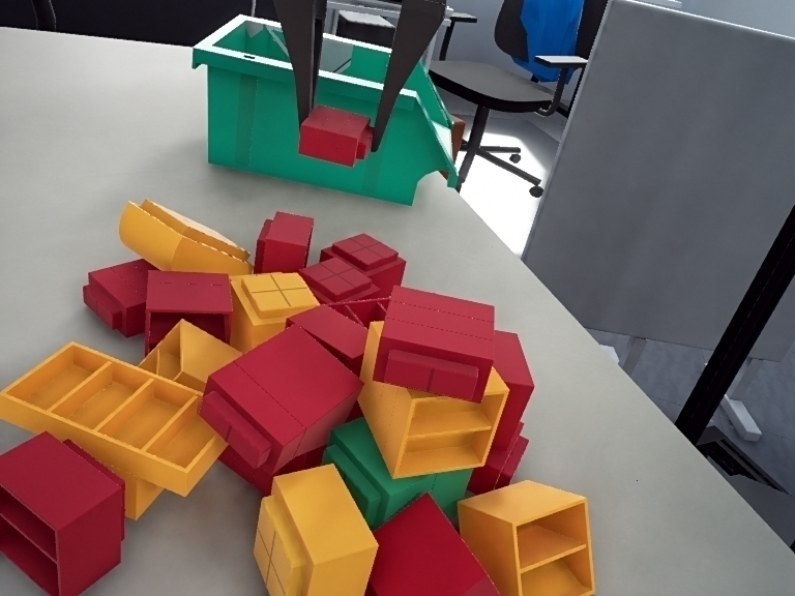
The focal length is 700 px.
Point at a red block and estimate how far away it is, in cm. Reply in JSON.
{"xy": [337, 135], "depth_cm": 34.0}
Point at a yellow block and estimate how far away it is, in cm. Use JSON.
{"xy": [300, 548], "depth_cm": 18.8}
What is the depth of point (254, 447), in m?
0.198
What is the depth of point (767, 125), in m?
1.381
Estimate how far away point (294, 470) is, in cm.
24.7
